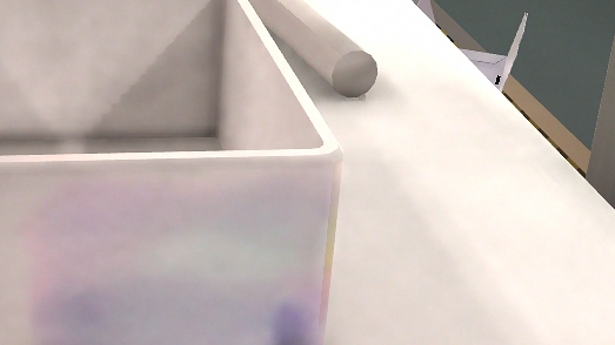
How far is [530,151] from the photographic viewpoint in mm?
654

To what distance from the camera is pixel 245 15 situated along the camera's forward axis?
21.10 inches

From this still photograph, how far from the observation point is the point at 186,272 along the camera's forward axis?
1.341ft

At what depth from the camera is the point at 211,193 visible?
15.65 inches

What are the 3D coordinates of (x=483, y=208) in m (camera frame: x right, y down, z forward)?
(0.085, 0.017, 0.578)

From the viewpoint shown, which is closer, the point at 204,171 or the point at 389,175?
the point at 204,171

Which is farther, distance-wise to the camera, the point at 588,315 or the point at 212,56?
the point at 212,56

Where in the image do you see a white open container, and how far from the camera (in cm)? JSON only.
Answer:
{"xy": [66, 185], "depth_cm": 38.4}

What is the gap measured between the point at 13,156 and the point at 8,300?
50mm

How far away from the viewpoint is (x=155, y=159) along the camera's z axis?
15.33 inches

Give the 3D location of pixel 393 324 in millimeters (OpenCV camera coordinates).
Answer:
(34, 61, 476)

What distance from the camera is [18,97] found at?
57.5cm

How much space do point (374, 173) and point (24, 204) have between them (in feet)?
0.831

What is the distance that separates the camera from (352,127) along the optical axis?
2.152 feet

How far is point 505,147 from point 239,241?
27.6 centimetres

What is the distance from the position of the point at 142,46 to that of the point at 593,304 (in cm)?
24.3

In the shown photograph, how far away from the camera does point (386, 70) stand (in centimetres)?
74.2

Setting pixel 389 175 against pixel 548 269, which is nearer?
pixel 548 269
